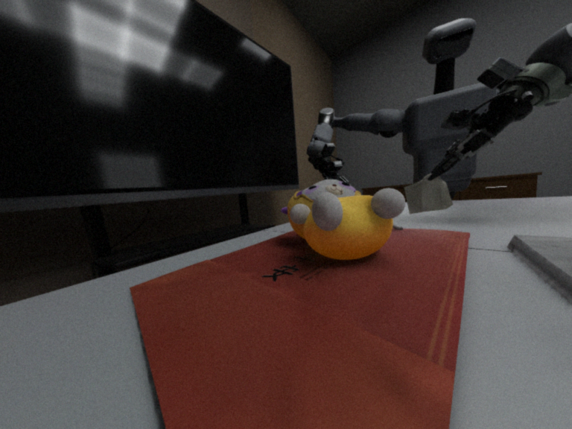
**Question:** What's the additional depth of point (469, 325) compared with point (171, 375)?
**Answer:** about 2.4 centimetres

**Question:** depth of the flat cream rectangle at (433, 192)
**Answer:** about 43.9 centimetres

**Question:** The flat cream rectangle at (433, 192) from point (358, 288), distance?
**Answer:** about 43.3 centimetres

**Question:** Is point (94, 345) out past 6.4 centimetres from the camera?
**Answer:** yes

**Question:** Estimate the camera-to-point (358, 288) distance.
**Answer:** about 15.7 centimetres

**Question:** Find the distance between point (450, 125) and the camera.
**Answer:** about 40.8 centimetres

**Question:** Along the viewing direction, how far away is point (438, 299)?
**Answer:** about 13.2 centimetres

